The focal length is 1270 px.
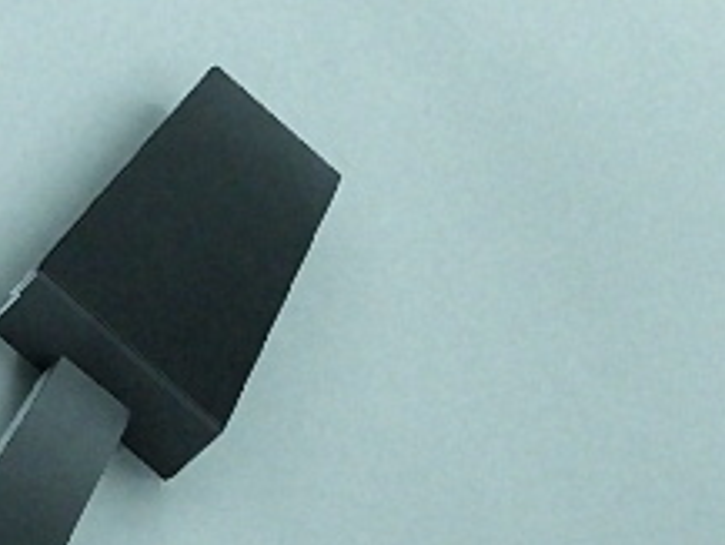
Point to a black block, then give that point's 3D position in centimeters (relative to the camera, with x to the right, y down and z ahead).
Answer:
[158,342], at (-2.0, 0.7, 12.1)

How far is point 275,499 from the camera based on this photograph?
5.37 inches

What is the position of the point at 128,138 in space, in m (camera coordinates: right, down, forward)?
(-0.031, -0.018, 0.164)

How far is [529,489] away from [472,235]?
0.059 metres

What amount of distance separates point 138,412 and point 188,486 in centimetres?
1.1

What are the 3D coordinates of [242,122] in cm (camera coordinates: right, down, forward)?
(-1.6, -2.0, 16.6)

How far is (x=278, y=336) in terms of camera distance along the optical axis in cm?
15.9

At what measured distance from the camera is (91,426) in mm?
115

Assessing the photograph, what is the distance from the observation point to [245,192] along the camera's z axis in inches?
6.06

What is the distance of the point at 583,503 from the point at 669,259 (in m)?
0.121

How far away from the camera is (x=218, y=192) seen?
0.149m

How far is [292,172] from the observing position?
167 millimetres

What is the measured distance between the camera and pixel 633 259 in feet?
0.915

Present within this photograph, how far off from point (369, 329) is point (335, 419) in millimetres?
24

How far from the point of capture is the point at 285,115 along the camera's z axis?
0.205 metres
